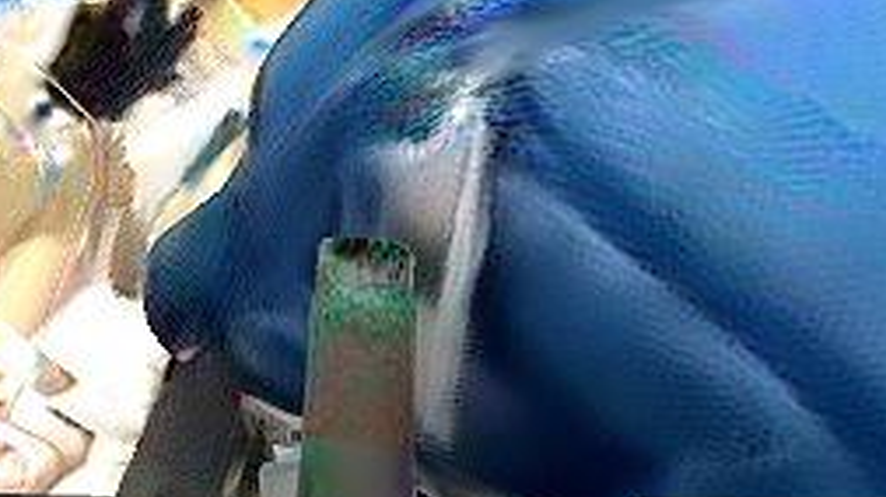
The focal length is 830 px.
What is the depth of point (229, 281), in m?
0.369
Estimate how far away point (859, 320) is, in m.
0.195
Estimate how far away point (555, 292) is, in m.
0.231
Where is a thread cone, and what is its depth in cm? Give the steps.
Location: (344, 414)
Edge pixels: (302, 437), (413, 437)
Size in the image = 413 - 302 = 111 px
True size ≈ 2.0 cm
Distance from the camera = focal length · true size / size in the image = 830 · 2.0 / 111 = 15.0 cm
